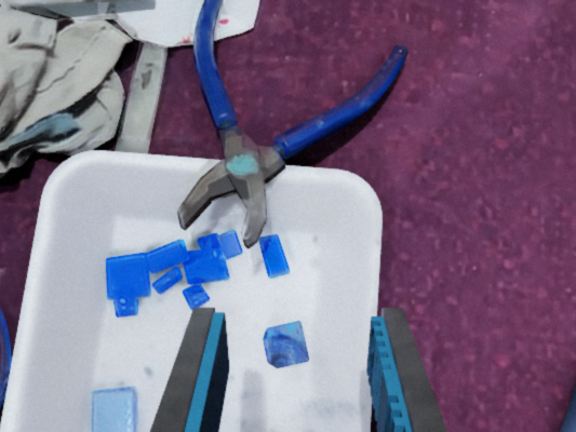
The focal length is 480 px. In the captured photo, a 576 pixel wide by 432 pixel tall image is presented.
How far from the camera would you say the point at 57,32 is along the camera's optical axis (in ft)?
0.828

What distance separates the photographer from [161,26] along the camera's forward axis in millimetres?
262

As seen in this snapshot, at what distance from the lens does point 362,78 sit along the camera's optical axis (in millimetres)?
258

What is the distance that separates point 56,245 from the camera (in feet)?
0.738

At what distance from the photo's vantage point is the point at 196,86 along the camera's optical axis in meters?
0.259

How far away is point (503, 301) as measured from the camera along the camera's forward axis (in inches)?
9.19

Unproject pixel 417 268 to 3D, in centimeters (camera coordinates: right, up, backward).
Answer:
(6.4, -2.6, -23.7)

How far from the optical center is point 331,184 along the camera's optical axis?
0.226 metres

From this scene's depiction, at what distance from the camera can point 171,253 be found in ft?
0.760

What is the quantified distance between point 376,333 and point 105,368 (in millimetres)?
154

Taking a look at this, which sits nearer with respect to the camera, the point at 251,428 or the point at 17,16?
the point at 251,428

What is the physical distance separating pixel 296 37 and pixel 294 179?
8.9cm

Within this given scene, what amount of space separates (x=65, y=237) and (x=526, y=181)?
0.229 metres

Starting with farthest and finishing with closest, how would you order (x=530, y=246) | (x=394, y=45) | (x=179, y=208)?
(x=394, y=45), (x=530, y=246), (x=179, y=208)

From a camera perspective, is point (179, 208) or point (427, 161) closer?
point (179, 208)

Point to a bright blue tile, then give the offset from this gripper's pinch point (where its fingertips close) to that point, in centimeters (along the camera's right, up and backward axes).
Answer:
(134,275), offset (-7.7, 0.7, -9.4)

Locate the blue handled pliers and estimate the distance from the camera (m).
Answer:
(239, 173), 0.216 m

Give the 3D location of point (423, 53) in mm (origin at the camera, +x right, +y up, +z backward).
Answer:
(73, 88, -260)

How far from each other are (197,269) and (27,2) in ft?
0.543
